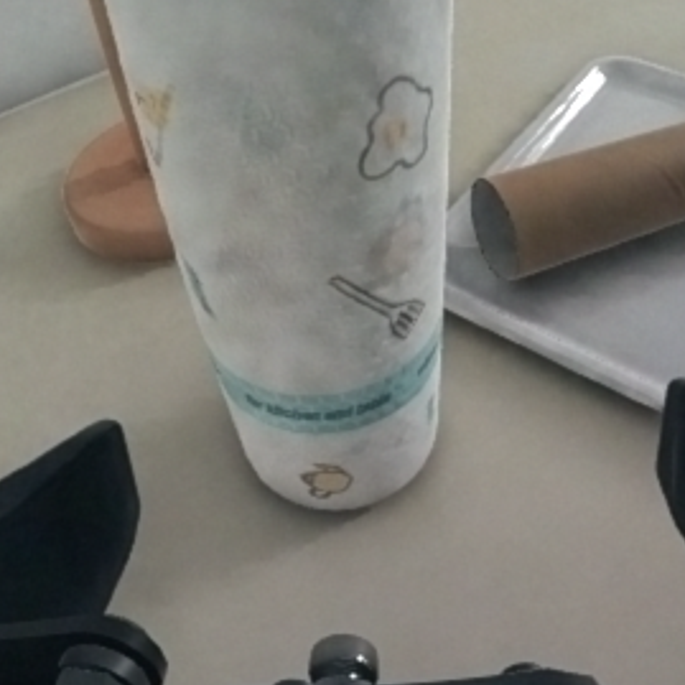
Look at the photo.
Operator: What's nearer the camera in this picture, pixel (42, 235) or pixel (49, 553)?
Robot: pixel (49, 553)
Operator: What's nearer the camera in this picture, pixel (599, 266) or pixel (416, 317)?
Robot: pixel (416, 317)
Operator: What's nearer the camera in this picture, pixel (434, 627) or pixel (429, 233)?
Robot: pixel (429, 233)
Operator: In this picture, how far from the camera is pixel (586, 482)? A rough figure will do.
Robot: 26 cm
Operator: How far is pixel (416, 317) to pixel (586, 482)? A rough figure will do.
Robot: 12 cm
